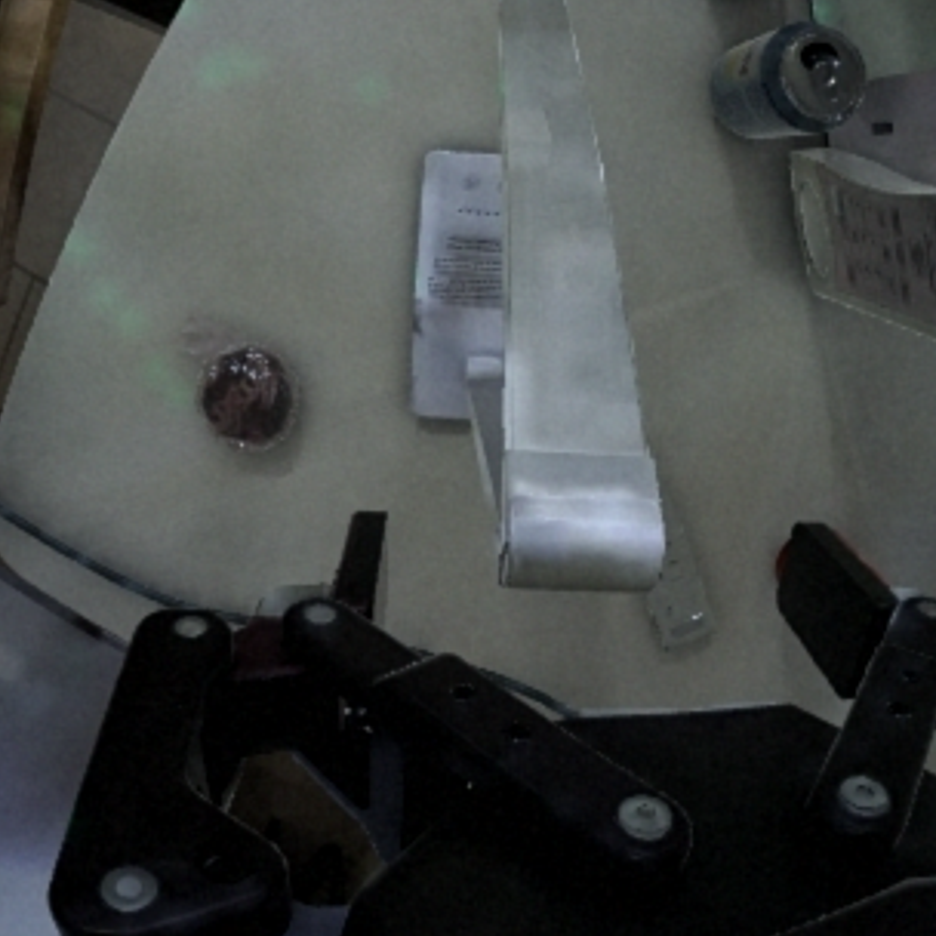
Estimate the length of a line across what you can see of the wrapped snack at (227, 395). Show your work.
Physical span ≈ 7.1 cm
Edges: (209, 433), (255, 342)
Apparent span = √((255 - 209)² + (433 - 342)²) = 102 px
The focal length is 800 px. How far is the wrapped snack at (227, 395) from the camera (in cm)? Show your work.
Distance from the camera = focal length · physical span / apparent span = 800 · 7.1 / 102 = 55.7 cm
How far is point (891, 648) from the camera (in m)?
0.097
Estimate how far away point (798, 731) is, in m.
0.091
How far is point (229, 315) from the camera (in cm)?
54.1
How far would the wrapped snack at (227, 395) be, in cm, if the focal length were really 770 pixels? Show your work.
Distance from the camera = focal length · physical span / apparent span = 770 · 7.1 / 102 = 53.6 cm
